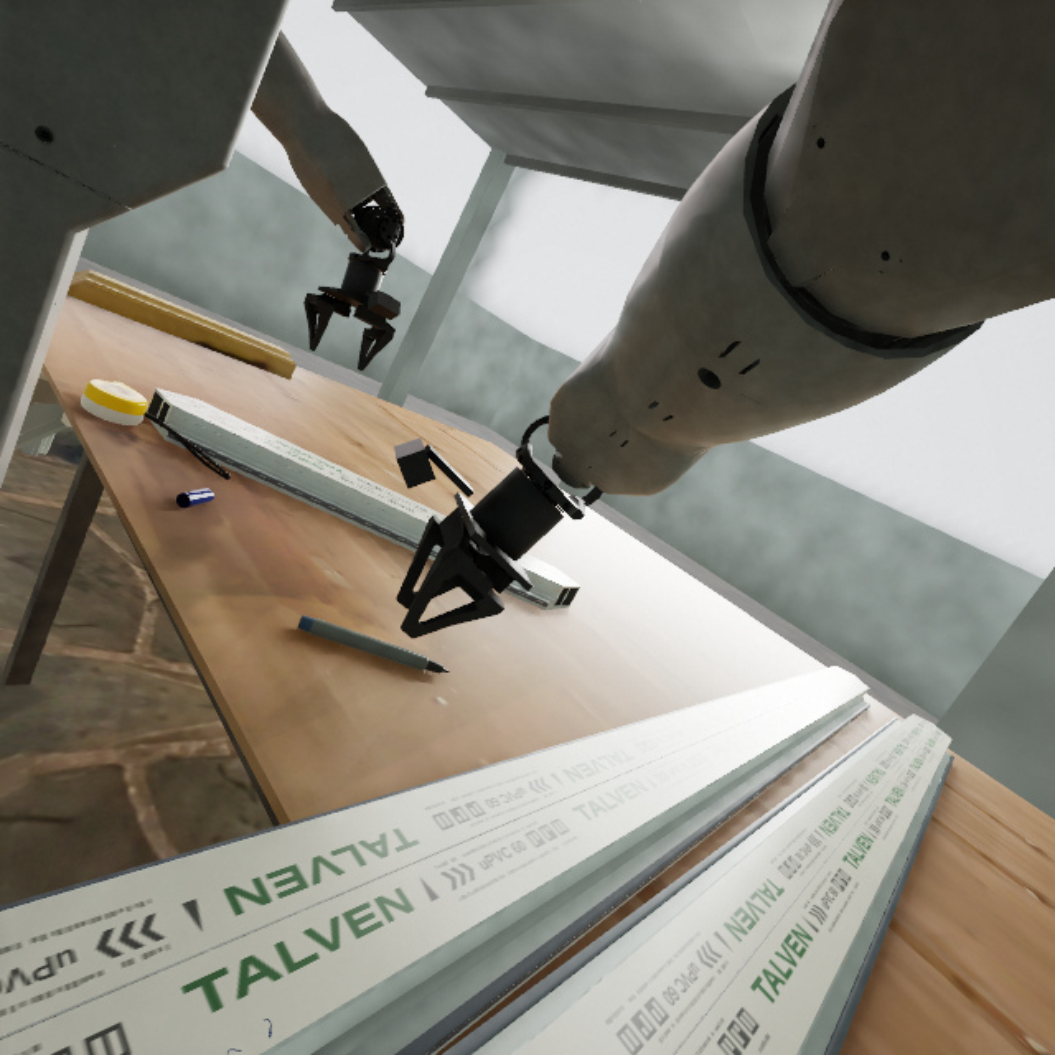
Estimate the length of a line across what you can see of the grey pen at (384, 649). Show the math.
Physical size ~ 13.3 cm
Edge pixels: (300, 621), (449, 671)
Size in pixels = sqrt((449 - 300)**2 + (671 - 621)**2) = 157 px
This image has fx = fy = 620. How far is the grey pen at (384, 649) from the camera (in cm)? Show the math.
Depth = focal length * physical size / size in pixels = 620 * 13.3 / 157 = 52.5 cm
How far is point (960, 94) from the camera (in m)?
0.12
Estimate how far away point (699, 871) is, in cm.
45.0
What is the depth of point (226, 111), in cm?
37.7
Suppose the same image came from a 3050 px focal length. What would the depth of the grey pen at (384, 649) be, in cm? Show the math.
Depth = focal length * physical size / size in pixels = 3050 * 13.3 / 157 = 258.4 cm
